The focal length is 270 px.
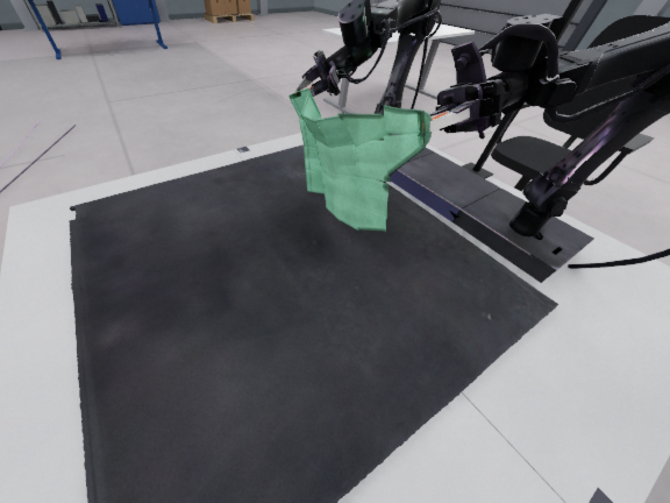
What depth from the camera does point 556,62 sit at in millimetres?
462

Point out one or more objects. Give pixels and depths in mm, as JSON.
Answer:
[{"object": "shirt", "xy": [344, 174], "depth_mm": 635}]

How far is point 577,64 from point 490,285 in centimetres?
45.7

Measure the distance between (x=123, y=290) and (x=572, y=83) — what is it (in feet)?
3.120

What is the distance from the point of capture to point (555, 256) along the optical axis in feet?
2.612

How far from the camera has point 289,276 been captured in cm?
66.7

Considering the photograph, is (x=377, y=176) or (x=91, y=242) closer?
(x=377, y=176)

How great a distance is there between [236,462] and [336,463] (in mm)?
161

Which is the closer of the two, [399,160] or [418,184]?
[399,160]

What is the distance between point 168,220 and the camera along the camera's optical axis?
72.9cm

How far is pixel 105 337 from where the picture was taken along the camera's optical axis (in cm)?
48.3

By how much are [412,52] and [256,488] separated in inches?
45.01

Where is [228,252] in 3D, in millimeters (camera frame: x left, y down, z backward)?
(302, 0, -687)

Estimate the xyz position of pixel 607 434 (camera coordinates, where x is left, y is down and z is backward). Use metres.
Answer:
(-0.466, 0.324, -0.570)

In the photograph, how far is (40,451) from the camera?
1.185 feet

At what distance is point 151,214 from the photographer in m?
0.734

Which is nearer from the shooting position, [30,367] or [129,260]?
[30,367]

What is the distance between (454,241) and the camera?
846mm
